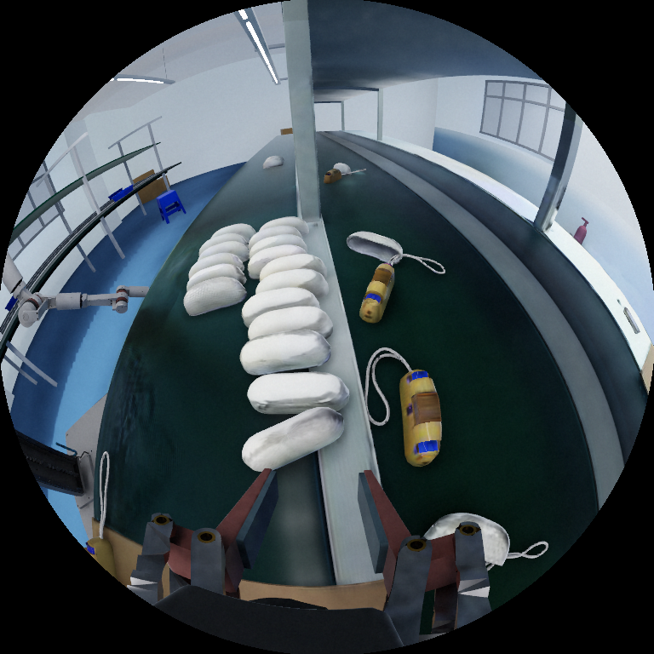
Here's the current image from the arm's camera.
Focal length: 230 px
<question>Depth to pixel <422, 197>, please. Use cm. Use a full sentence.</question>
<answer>Relative to the camera, pixel <422, 197> sits at a depth of 54.0 cm.</answer>
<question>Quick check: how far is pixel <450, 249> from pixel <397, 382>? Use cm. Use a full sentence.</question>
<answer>The actual distance between pixel <450, 249> and pixel <397, 382> is close to 30.5 cm.</answer>
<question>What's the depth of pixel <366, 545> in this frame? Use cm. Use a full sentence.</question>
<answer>Pixel <366, 545> lies at roughly 12.4 cm from the camera.</answer>
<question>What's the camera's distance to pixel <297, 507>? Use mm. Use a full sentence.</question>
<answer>In camera coordinates, pixel <297, 507> has a depth of 149 mm.</answer>
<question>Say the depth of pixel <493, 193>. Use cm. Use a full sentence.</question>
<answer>In this image, the depth of pixel <493, 193> is roughly 65.9 cm.</answer>
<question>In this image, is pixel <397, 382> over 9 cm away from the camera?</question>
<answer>Yes.</answer>
